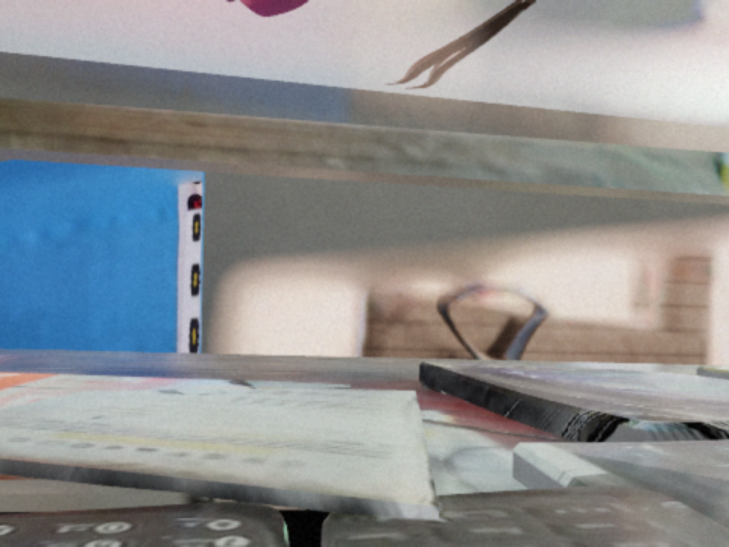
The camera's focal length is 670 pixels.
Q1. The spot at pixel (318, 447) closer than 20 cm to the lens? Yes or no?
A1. Yes

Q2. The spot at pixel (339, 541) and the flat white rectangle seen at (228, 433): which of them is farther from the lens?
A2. The flat white rectangle seen at (228, 433)

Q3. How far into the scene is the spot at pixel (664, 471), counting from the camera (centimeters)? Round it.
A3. 14 cm

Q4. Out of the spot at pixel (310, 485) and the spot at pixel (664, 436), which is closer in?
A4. The spot at pixel (310, 485)

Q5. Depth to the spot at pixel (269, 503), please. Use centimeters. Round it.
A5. 10 cm

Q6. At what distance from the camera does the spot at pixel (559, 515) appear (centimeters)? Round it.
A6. 10 cm

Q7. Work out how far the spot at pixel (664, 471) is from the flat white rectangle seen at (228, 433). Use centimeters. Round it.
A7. 9 cm

